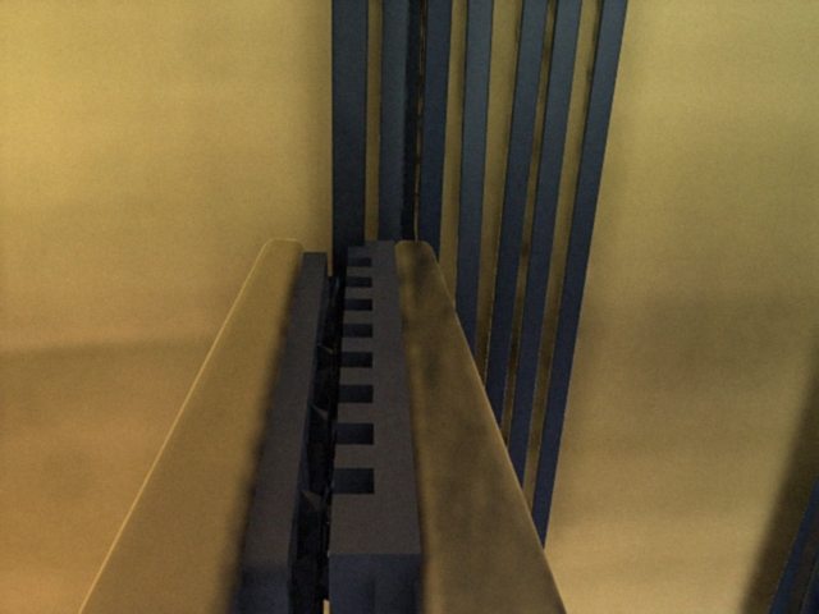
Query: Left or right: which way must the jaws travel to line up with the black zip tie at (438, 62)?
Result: Right
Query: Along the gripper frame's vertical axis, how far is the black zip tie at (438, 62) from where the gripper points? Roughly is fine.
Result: Up 1 inch
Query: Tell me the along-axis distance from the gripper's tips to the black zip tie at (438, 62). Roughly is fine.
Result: 1 inch
